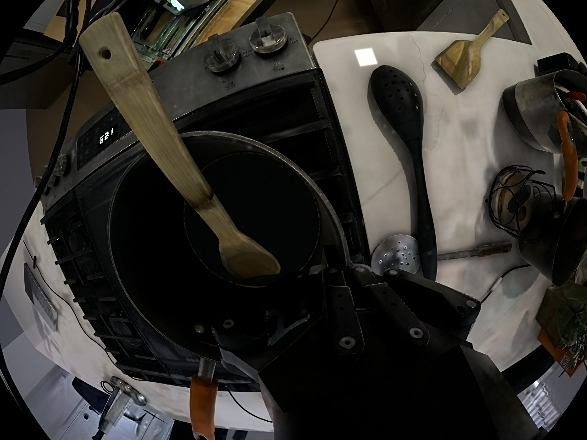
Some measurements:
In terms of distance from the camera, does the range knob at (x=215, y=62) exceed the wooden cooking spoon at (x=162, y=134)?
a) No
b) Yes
b) Yes

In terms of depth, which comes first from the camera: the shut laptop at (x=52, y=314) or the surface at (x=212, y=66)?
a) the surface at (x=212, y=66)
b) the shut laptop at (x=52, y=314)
a) the surface at (x=212, y=66)

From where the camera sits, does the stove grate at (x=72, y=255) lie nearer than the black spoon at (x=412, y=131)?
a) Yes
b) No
b) No

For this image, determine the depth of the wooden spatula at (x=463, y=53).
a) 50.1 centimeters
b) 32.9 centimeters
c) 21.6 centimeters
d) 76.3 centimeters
c) 21.6 centimeters

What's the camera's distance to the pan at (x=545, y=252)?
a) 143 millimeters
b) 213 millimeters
b) 213 millimeters

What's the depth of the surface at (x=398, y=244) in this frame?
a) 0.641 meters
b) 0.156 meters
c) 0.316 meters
c) 0.316 meters

